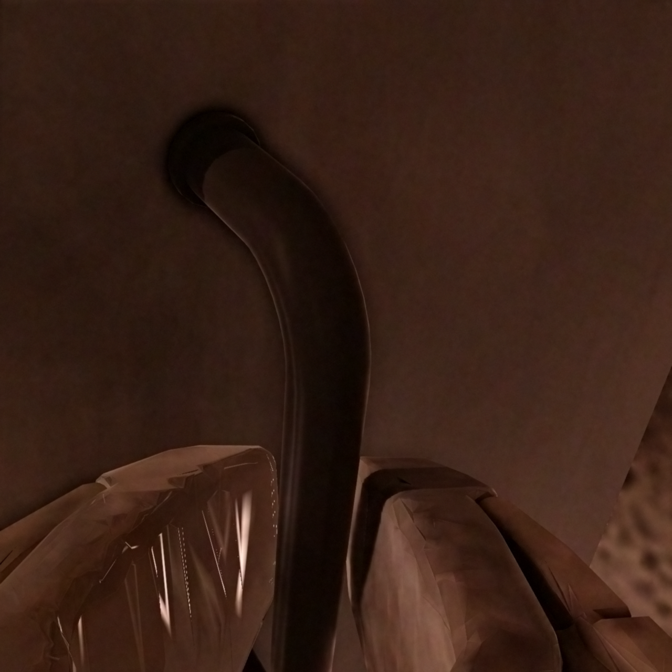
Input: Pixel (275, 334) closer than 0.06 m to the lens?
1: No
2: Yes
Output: 1: No
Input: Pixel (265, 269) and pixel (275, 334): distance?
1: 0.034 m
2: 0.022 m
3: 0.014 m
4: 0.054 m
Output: 1: 0.034 m
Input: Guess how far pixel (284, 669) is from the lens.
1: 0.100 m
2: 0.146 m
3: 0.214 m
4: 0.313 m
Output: 1: 0.100 m
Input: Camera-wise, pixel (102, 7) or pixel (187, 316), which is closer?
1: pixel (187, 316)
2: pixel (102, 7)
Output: 2: pixel (102, 7)
